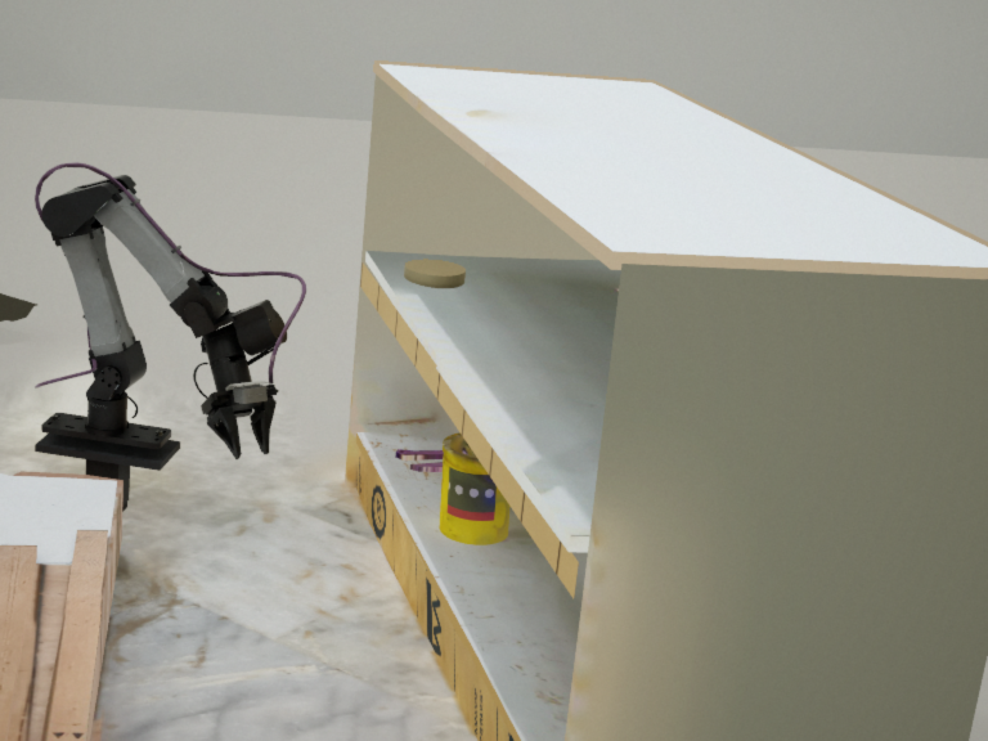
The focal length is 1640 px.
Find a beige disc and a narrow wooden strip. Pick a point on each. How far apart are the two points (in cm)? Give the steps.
Beige disc: pixel (430, 269), depth ≈ 266.3 cm
Narrow wooden strip: pixel (88, 544), depth ≈ 234.6 cm
Gap across the image ≈ 63.0 cm
Depth gap = 266.3 − 234.6 = 31.7 cm
Straight-line distance = √(gap across the image² + depth gap²) = √(63.0² + 31.7²) = 70.5 cm
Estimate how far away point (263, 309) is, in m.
2.540
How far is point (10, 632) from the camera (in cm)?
206.3
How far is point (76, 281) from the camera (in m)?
2.585
